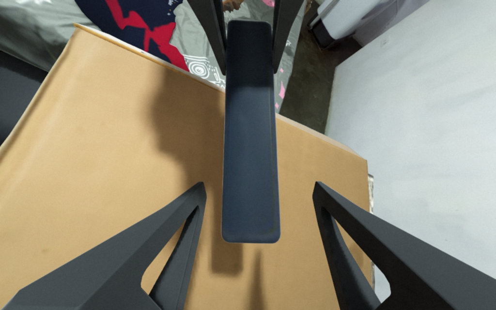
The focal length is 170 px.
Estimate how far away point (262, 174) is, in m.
0.108
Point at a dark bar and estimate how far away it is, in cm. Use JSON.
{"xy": [253, 211], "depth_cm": 10.4}
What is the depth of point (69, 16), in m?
0.507
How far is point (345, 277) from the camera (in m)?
0.079
